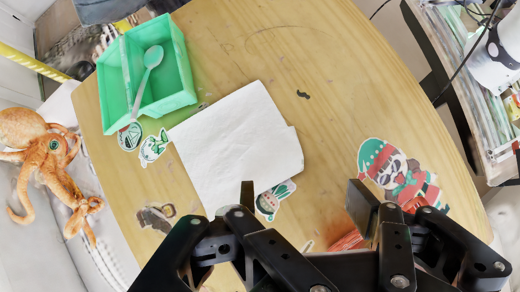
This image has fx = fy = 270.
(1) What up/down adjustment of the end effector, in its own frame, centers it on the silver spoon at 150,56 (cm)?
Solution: up by 10.4
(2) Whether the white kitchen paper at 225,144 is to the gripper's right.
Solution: Nope.
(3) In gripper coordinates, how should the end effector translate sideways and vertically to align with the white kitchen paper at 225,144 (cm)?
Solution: left by 6.4, then down by 2.6
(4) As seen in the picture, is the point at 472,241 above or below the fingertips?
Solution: Below.
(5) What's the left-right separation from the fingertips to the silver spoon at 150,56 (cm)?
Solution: left by 19.3
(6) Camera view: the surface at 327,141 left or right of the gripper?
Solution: right
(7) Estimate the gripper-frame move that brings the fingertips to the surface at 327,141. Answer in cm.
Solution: right by 7.2, then down by 1.6, then forward by 18.9
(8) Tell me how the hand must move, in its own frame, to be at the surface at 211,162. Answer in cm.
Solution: left by 8.3, then down by 5.0, then forward by 19.7
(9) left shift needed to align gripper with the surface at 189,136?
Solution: Yep.
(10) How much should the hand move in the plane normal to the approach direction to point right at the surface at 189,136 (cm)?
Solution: left by 11.7, then down by 1.7
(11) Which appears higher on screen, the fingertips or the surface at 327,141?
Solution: The surface at 327,141.
